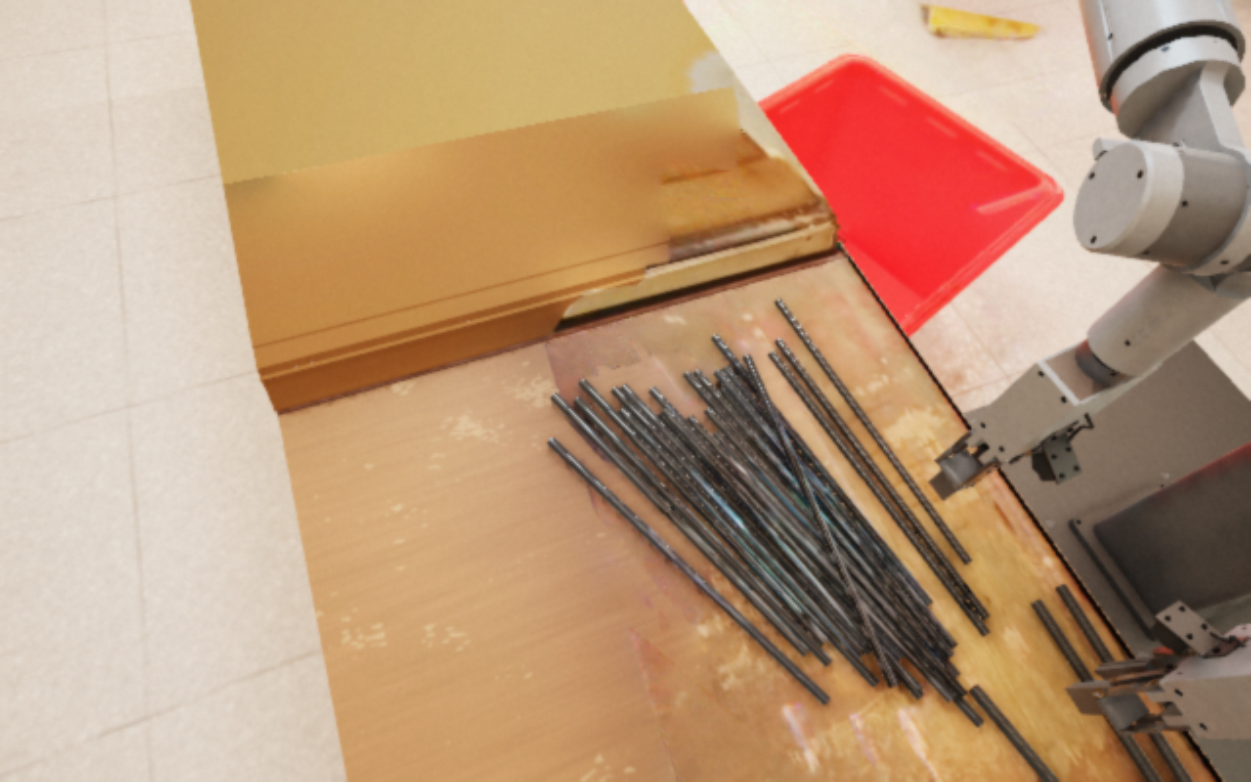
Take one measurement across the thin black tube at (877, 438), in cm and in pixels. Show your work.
Real span ≈ 35.4 cm
Edge pixels: (776, 299), (968, 562)
Apparent span = √((968 − 776)² + (562 − 299)²) = 326 px
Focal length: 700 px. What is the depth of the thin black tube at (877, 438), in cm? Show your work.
Distance = focal length × real span ÷ apparent span = 700 × 35.4 ÷ 326 = 76.0 cm
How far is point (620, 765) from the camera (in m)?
0.587
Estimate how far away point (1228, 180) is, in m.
0.353
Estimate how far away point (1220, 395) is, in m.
1.122
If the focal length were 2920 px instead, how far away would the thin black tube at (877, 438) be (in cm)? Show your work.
Distance = focal length × real span ÷ apparent span = 2920 × 35.4 ÷ 326 = 317.1 cm
